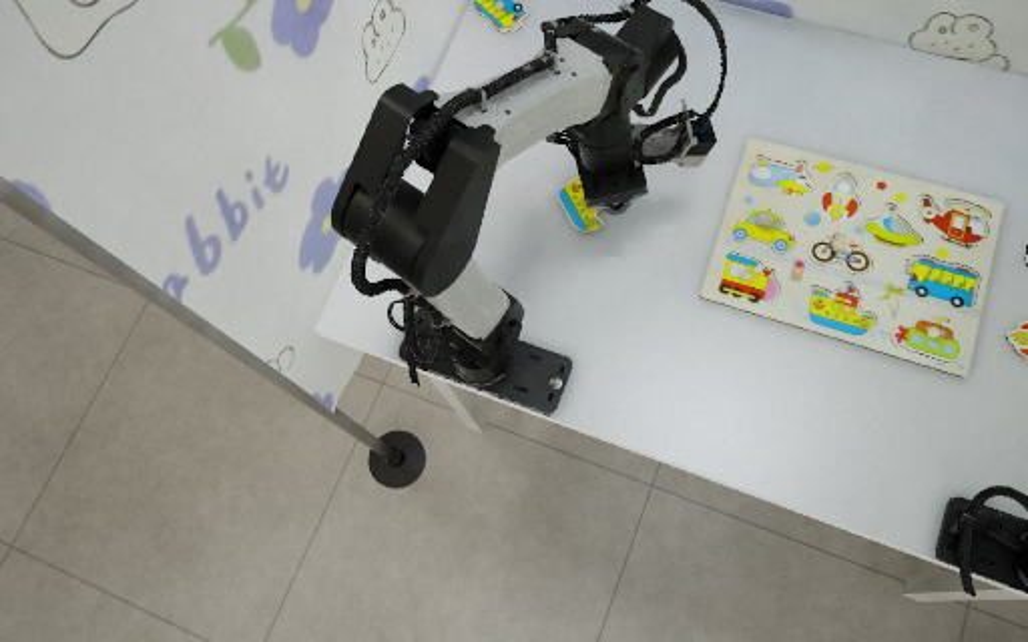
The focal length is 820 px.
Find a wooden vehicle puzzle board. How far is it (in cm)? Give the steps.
Pixel: (926, 255)
Edges: (727, 212), (985, 291)
Size in the image = sqrt((985 - 727)**2 + (291 - 212)**2) = 270 px
Actual size ~ 30.0 cm
Distance = focal length * actual size / size in the image = 820 * 30.0 / 270 = 91.1 cm
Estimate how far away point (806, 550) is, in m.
1.557
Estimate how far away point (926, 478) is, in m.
0.875
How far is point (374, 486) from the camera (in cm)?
168.8
